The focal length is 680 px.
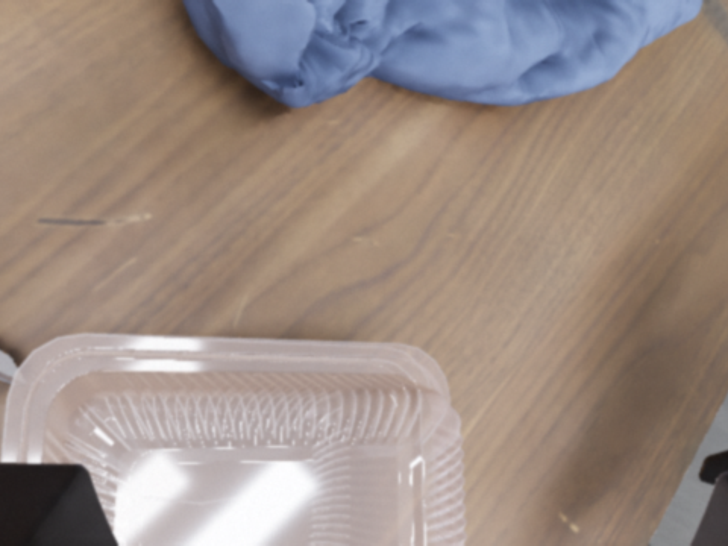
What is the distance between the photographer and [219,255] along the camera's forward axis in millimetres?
260

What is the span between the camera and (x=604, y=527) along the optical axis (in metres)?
0.315

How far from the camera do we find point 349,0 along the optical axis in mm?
264

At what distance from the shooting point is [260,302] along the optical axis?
0.263 metres

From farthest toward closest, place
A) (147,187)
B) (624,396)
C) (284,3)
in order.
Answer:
(624,396)
(147,187)
(284,3)

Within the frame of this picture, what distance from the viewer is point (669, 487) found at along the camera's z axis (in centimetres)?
33.7

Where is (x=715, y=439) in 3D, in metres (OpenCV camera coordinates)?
(0.546, 0.258, 1.056)

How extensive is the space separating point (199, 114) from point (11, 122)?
67 mm

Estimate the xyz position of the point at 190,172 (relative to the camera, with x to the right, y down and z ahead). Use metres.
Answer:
(-0.067, -0.039, 0.261)

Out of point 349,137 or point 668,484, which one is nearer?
point 349,137

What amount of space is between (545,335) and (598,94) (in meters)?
0.142

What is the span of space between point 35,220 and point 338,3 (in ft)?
0.438

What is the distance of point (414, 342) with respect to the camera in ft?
0.952

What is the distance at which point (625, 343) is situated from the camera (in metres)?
0.343

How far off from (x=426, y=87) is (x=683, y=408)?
21.2 centimetres

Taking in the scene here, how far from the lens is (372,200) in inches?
11.59

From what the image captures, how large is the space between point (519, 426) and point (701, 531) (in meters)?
0.259

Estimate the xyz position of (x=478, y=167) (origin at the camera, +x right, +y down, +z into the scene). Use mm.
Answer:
(55, -50, 324)

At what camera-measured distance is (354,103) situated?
30.0 cm

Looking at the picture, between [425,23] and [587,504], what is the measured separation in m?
0.227

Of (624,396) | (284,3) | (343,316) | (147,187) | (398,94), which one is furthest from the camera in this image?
(624,396)

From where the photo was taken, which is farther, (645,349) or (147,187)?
(645,349)

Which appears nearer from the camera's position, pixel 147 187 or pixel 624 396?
pixel 147 187
